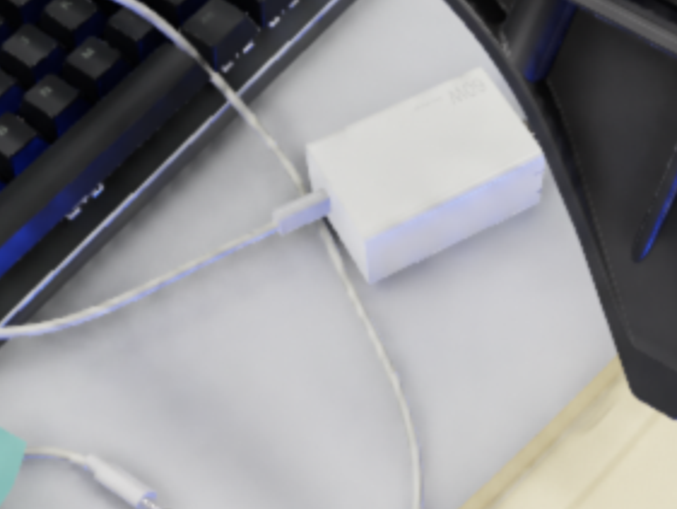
Along the camera's viewing axis, the point at [536, 445] is 45 centimeters out.
Seen from the camera, the point at [66, 490] lies at a depth of 46 centimeters.
Of the white charger at [389, 220] and the point at [497, 39], the lower depth value goes to the point at [497, 39].
The photo places the point at [10, 121] at a depth of 48 centimeters.
As for the point at [613, 100] and the point at [116, 141], the farther away is the point at [116, 141].
The photo places the point at [95, 505] at a depth of 45 centimeters.
